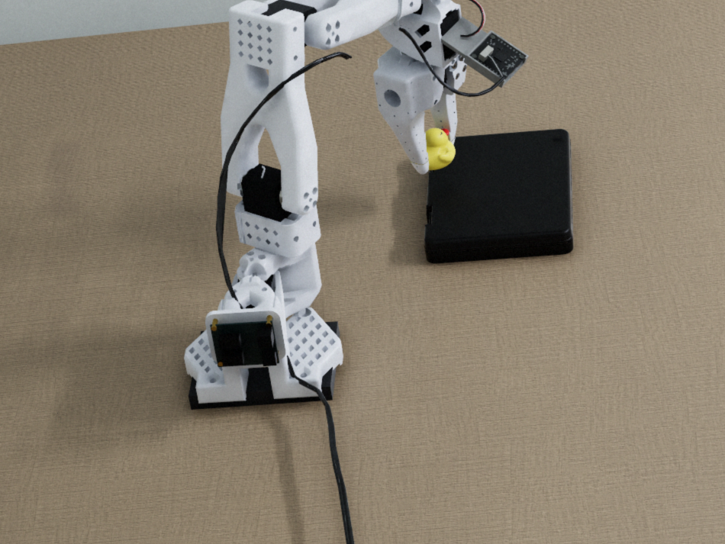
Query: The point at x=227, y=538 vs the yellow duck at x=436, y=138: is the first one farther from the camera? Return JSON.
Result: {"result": false}
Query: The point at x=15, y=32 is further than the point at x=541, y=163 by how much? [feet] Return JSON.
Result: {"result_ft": 1.0}
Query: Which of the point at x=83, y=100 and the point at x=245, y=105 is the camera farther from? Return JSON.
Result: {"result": "point at x=83, y=100"}
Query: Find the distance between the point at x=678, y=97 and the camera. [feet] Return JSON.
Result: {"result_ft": 6.5}
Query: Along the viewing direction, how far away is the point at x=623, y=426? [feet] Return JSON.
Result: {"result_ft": 5.3}
